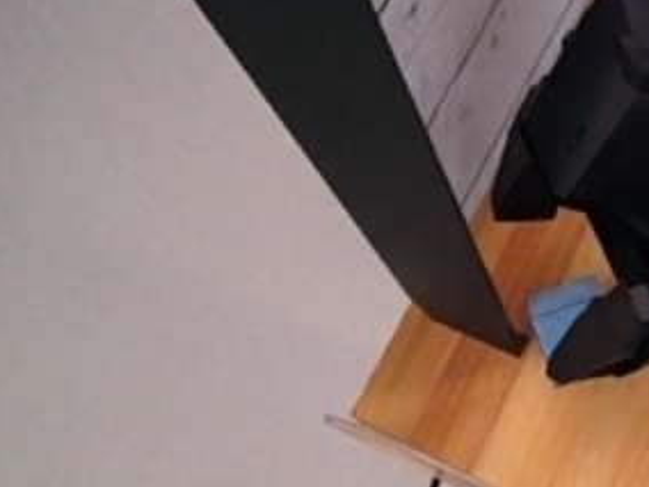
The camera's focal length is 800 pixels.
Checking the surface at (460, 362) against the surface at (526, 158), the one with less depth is the surface at (526, 158).
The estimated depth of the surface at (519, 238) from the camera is 0.321 meters.
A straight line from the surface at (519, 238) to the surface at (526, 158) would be 0.084 meters long.
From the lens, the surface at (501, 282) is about 0.315 meters away.
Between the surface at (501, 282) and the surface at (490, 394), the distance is 0.047 meters.
